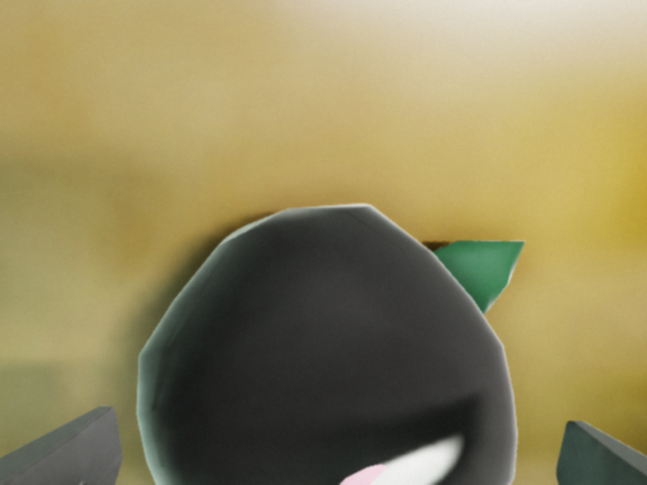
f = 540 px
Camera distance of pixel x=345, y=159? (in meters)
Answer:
Around 0.140m.
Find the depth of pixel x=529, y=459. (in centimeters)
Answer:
Around 17.6cm.
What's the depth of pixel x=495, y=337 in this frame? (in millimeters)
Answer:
I'd estimate 133mm.
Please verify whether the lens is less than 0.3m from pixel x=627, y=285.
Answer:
Yes.
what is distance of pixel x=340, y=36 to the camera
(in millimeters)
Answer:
It's about 129mm away.
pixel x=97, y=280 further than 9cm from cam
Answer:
Yes.
